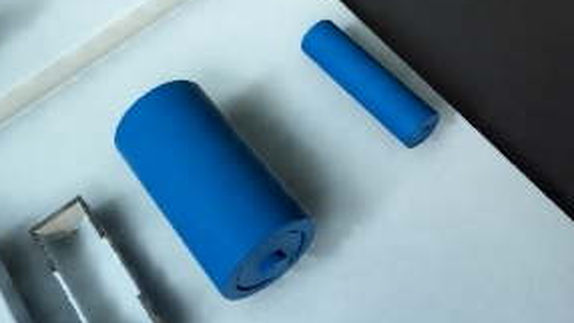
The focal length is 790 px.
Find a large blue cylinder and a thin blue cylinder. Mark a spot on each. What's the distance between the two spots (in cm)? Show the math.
Large blue cylinder: at (167, 133), depth ≈ 22.3 cm
Thin blue cylinder: at (368, 85), depth ≈ 24.2 cm
Gap across the image ≈ 6.2 cm
Depth gap = 24.2 - 22.3 = 1.9 cm
Distance = sqrt(gap across the image^2 + depth gap^2) = sqrt(6.2^2 + 1.9^2) = 6.5 cm
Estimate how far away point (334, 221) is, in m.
0.234
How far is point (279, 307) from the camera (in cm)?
22.4
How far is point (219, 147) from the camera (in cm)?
22.0
